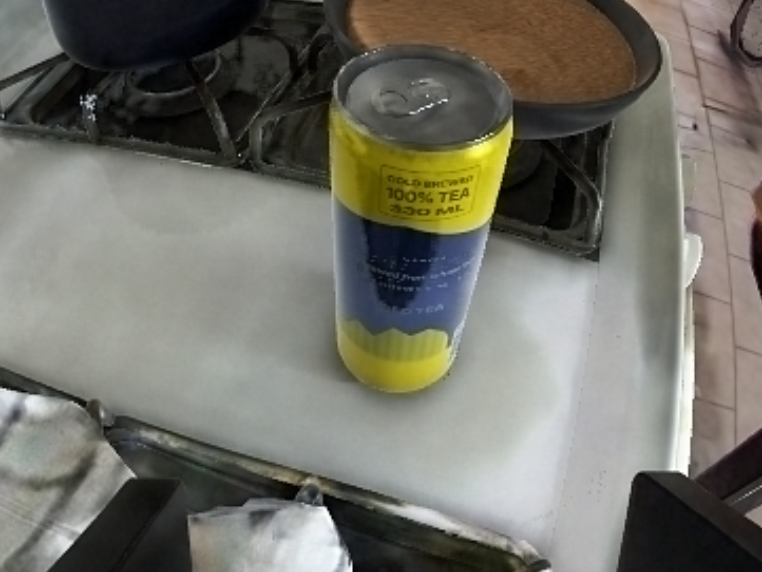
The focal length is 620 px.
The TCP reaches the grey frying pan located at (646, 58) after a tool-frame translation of 18 centimeters to the right, 17 centimeters up and 26 centimeters forward.
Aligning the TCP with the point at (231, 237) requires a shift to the left.
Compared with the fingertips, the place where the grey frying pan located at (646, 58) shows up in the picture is higher.
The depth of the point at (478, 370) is 29 centimeters.
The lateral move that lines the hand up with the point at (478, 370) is 6 centimeters to the right.
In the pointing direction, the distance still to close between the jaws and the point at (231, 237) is 26 centimeters.
